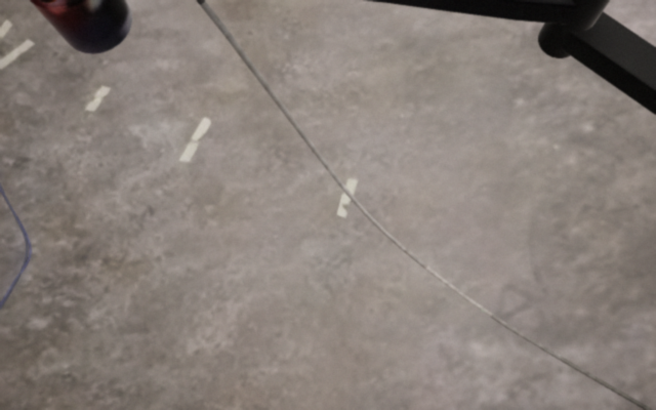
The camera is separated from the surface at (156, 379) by 4.6 ft.
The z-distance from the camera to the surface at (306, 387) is 4.5 ft.
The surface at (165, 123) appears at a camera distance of 5.1 ft.
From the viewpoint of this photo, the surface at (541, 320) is 4.6 ft away.
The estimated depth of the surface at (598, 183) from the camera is 4.9 ft.
